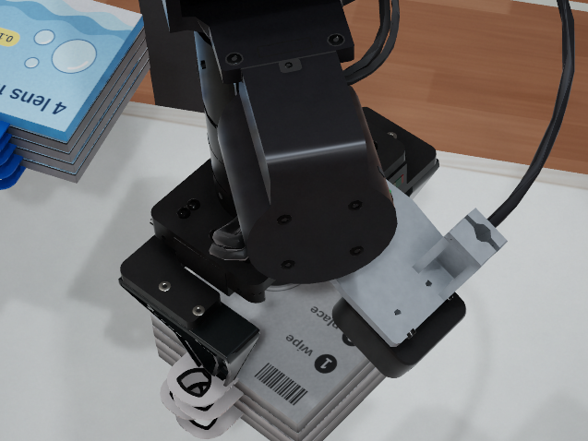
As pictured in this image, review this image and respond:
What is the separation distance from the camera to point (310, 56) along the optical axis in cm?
61.0

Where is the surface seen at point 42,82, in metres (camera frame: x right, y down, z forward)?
(-0.134, -0.074, 0.897)

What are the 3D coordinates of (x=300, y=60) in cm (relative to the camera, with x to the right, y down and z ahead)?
(0.2, -5.8, 60.9)

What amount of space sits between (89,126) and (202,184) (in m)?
0.184

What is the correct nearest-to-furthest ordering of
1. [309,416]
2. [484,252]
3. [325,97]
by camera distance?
1. [325,97]
2. [484,252]
3. [309,416]

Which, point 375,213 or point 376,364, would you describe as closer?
point 375,213

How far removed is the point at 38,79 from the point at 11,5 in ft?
0.197

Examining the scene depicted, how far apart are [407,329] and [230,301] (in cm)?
14.3

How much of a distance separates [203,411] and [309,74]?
0.768ft

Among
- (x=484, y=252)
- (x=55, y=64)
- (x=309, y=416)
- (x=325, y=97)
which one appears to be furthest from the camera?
(x=55, y=64)

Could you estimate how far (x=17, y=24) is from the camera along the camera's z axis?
3.033 ft

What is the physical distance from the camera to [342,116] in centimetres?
59.1

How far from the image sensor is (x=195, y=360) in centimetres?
78.6

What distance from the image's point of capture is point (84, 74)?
0.899 meters

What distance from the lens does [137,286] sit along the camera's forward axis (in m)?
0.730

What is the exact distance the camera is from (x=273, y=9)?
2.055 ft

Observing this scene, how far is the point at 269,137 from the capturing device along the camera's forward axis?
58.6 cm

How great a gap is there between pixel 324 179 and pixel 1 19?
1.285ft

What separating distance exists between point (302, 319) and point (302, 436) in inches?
2.28

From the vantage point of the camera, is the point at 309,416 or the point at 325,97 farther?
the point at 309,416

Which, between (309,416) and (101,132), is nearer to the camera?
(309,416)

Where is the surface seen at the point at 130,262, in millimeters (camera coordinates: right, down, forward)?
(-72, 18, 737)

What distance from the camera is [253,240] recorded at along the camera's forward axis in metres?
0.606
